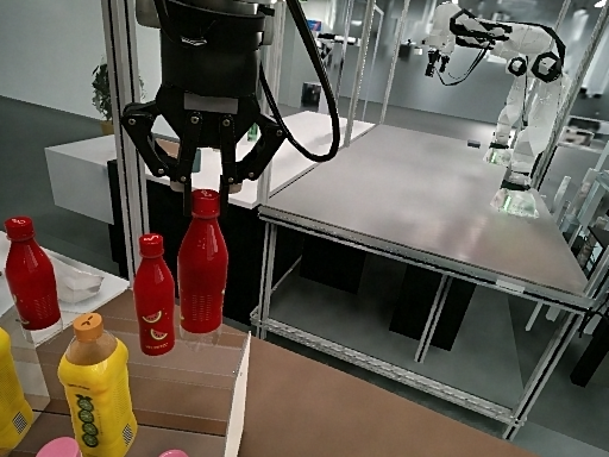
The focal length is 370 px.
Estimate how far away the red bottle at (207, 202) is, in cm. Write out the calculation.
True size: about 2.6 cm
Edges: (191, 202), (220, 202)
Size in the image = 220 - 191 = 29 px
Depth = focal length * true size / size in the image = 370 * 2.6 / 29 = 33.2 cm
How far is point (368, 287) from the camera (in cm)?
215.0
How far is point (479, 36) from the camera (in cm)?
159.0
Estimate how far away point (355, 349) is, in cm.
169.3
